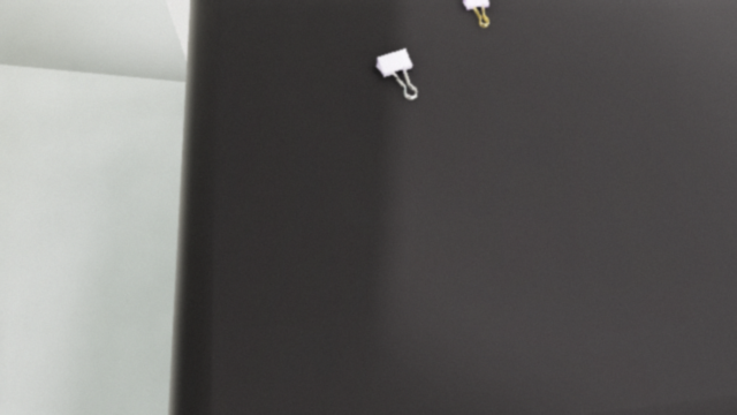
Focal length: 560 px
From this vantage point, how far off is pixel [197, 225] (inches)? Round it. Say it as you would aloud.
Twelve inches
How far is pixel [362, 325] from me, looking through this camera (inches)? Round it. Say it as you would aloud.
Eleven inches
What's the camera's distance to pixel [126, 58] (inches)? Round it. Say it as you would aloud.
Forty inches
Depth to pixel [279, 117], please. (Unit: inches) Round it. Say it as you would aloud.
Thirteen inches
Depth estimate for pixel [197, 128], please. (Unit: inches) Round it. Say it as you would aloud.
Thirteen inches
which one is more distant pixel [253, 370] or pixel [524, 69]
Pixel [524, 69]
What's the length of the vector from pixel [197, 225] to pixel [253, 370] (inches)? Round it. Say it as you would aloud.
Three inches
